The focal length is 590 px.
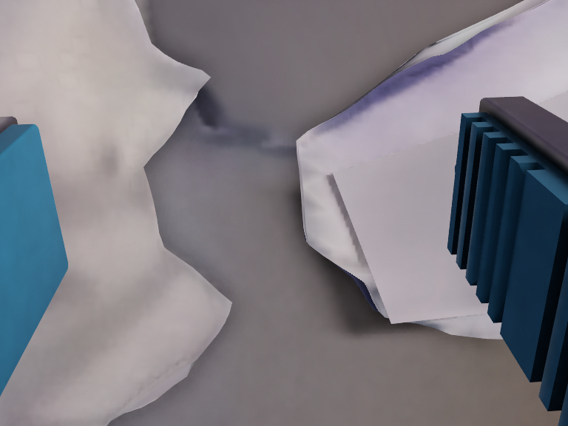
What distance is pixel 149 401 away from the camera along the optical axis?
0.696ft

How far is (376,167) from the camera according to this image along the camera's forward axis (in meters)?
0.210

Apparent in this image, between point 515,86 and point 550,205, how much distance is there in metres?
0.175

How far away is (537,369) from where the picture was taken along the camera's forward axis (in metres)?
0.059

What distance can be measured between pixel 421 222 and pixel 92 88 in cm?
12.1

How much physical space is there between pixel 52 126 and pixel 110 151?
18mm

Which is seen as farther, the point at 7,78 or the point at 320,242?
the point at 320,242

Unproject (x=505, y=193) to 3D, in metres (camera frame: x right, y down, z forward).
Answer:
(0.024, -0.002, 0.063)

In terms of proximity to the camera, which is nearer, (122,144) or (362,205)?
(122,144)

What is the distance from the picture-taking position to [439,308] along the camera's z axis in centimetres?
21.4

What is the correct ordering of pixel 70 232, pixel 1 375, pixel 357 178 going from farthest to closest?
pixel 357 178
pixel 70 232
pixel 1 375

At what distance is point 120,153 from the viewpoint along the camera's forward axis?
187 millimetres

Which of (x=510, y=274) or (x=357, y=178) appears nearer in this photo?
(x=510, y=274)

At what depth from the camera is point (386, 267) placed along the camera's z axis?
0.212 m

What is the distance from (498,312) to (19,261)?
0.180 feet

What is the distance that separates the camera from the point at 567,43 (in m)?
0.211

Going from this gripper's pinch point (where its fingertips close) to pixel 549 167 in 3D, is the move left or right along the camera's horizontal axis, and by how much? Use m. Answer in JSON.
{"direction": "right", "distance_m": 0.030}

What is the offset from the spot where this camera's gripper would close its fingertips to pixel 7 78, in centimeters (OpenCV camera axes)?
(-8.0, -3.8, 10.0)

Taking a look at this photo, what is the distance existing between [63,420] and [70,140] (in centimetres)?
9.6

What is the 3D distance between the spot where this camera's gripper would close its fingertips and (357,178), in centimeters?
13.3

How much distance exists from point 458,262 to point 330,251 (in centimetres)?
13.4

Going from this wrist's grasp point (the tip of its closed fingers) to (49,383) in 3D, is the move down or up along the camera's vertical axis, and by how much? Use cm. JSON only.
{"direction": "down", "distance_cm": 5.9}

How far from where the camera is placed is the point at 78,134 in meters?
0.181

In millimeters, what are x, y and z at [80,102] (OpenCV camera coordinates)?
(-64, -35, 186)

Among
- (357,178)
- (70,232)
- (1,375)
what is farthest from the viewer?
(357,178)

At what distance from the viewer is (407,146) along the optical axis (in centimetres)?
21.1

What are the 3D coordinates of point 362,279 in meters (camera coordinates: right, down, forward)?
(0.029, 0.024, 0.215)
